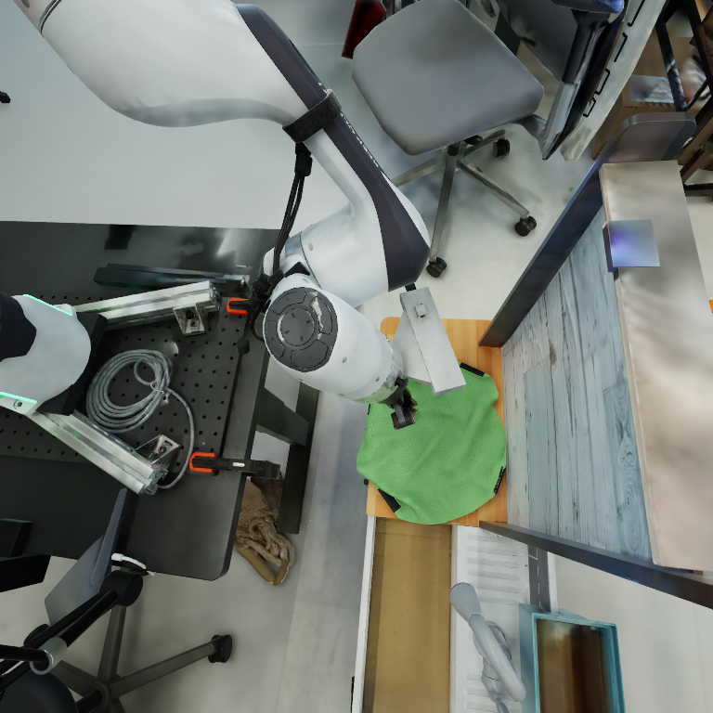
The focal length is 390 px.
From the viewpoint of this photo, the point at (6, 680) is 42.2 centimeters away.
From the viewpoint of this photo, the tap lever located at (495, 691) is 55.5 centimeters away.
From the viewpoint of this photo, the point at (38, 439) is 65.0 centimeters away.
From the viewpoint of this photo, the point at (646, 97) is 137.0 centimeters away.
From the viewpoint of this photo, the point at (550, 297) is 54.0 centimeters away.
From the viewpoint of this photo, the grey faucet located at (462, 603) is 50.9 centimeters away.
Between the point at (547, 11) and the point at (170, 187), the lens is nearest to the point at (547, 11).
